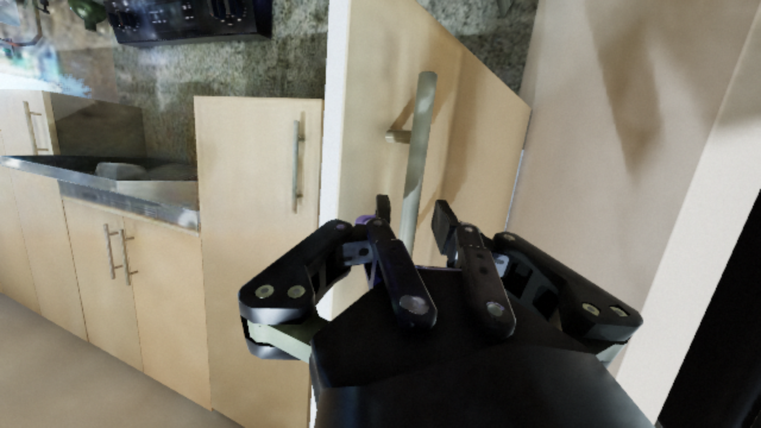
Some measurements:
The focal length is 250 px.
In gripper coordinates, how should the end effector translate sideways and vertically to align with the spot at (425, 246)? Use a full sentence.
The alignment correction needed for the spot at (425, 246) in the gripper's own frame is 2.7 cm to the right and 7.3 cm down.
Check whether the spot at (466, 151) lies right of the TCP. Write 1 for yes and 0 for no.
1
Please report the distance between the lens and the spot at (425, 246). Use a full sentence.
The distance between the camera and the spot at (425, 246) comes out to 26.0 cm.
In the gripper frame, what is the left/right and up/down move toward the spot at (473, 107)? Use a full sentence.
To center the spot at (473, 107) on the tool axis, the gripper moves 8.2 cm to the right and 5.4 cm up.
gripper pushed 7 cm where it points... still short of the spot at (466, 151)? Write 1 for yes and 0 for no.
1
